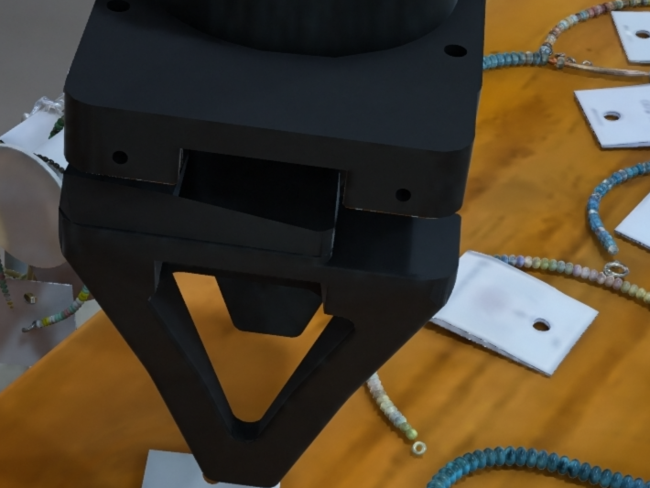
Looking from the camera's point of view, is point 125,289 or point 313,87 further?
point 125,289

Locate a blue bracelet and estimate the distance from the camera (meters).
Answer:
(593, 203), 0.507 meters

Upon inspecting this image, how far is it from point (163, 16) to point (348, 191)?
0.05 meters

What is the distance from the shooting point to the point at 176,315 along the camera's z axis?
13.58 inches

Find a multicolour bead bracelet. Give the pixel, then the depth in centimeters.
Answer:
(623, 3), 59.9 centimeters

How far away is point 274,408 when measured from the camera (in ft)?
1.19

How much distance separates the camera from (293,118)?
29.9 centimetres

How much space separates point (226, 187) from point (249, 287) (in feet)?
0.29

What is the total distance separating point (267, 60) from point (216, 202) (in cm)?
2.5

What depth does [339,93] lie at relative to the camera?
306 millimetres

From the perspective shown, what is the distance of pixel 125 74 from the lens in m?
0.30

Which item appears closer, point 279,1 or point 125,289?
point 279,1

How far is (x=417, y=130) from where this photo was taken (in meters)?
0.30

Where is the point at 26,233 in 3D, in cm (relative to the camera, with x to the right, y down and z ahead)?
(-9.3, -0.3, 59.4)

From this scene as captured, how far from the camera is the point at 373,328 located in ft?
1.08

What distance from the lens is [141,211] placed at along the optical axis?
31.4 centimetres

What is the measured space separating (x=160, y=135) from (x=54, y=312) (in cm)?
33.7

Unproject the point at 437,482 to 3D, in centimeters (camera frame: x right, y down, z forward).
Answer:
(2.4, 5.2, 41.4)

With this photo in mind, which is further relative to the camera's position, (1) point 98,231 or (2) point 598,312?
(2) point 598,312
